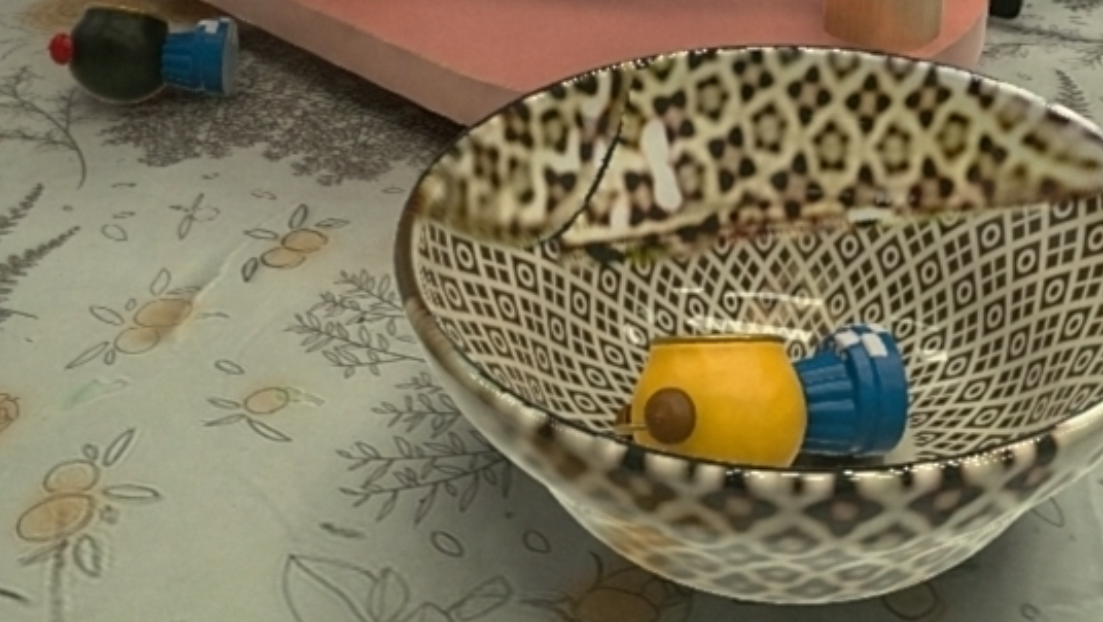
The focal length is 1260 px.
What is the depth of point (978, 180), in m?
0.239
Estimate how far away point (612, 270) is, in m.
0.242
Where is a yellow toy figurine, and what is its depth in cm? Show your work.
Pixel: (735, 373)
Opposite edges: (619, 408), (907, 389)
Size in pixels = sqrt((907 - 619)^2 + (408 - 389)^2) = 289 px
Real size: about 4.9 cm
Depth = focal length * real size / size in pixels = 1260 * 4.9 / 289 = 21.4 cm
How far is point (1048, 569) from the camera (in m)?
0.213
